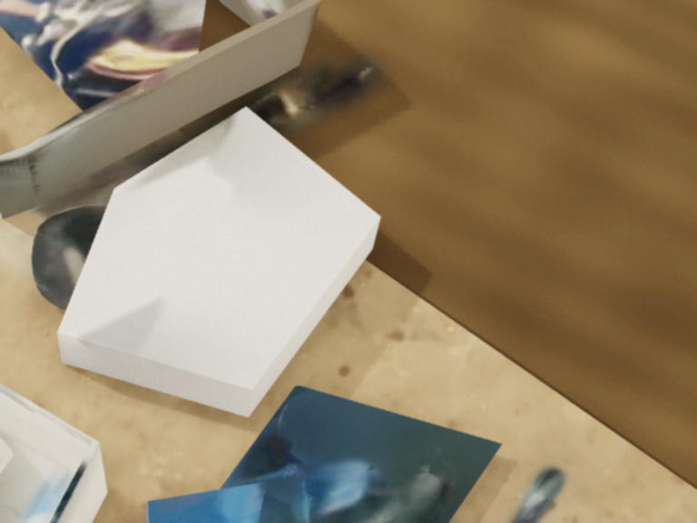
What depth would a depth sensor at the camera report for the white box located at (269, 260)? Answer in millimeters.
638 millimetres from the camera.
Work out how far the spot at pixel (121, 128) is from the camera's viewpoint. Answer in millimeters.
Roughly 662 millimetres.
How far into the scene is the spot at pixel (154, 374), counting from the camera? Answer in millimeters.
Approximately 623 millimetres.
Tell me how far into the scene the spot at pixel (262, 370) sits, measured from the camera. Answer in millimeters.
Estimated at 614 millimetres.
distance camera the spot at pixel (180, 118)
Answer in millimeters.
The camera is 691 millimetres from the spot at pixel (180, 118).
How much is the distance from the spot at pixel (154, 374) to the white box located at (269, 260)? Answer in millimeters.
roughly 67 millimetres
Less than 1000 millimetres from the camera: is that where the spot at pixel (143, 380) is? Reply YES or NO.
YES
